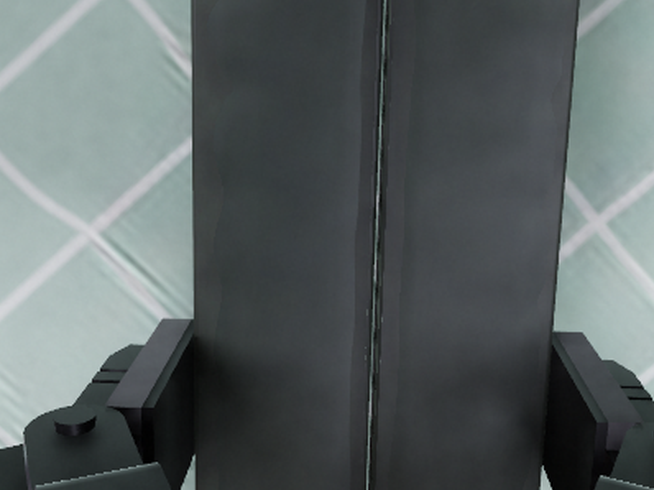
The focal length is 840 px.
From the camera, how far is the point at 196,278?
5.50 inches

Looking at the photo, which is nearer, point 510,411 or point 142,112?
point 510,411

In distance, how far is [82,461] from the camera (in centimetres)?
10.1

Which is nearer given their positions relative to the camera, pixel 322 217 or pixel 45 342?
pixel 322 217

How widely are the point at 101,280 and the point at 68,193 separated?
0.022 meters

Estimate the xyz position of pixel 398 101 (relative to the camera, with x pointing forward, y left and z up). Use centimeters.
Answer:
(13.1, -1.1, 2.2)

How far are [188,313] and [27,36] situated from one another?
7.4 centimetres

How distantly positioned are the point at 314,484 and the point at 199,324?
34 mm

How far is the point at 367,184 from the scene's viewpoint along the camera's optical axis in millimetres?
134

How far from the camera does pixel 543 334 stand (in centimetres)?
14.0

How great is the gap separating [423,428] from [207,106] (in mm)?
64

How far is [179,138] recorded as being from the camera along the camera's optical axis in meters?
0.197

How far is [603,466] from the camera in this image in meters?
0.115

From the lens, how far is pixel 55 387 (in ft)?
0.691

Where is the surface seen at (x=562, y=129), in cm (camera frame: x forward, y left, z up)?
(13.1, -3.7, 1.8)

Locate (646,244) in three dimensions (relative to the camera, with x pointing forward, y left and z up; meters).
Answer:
(0.201, -0.077, 0.000)

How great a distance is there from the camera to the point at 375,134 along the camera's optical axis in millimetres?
132

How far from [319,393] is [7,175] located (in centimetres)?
10.1

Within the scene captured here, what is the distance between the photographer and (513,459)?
0.146 meters

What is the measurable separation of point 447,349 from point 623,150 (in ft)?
0.274
